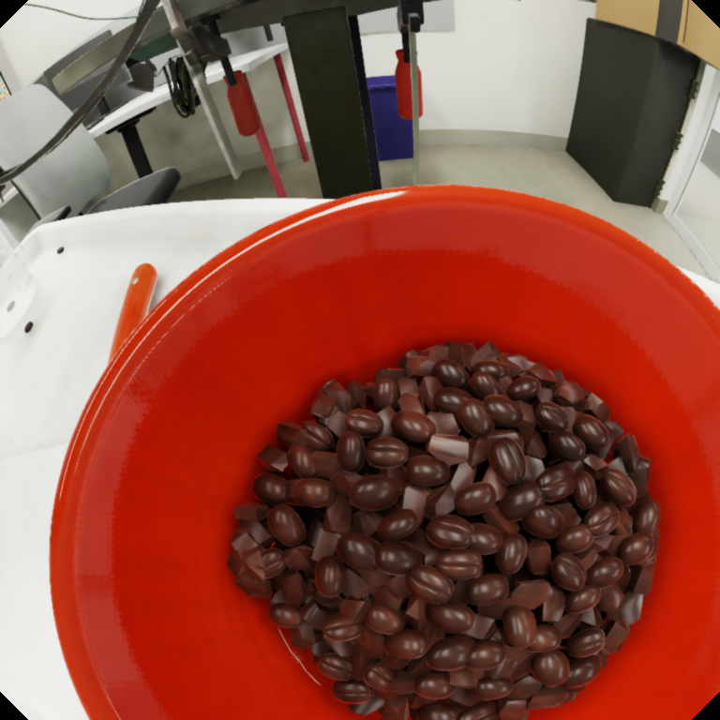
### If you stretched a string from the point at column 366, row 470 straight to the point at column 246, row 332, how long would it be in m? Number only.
0.049

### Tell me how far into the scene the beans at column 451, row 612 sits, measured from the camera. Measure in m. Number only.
0.055

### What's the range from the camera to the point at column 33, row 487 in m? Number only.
0.098

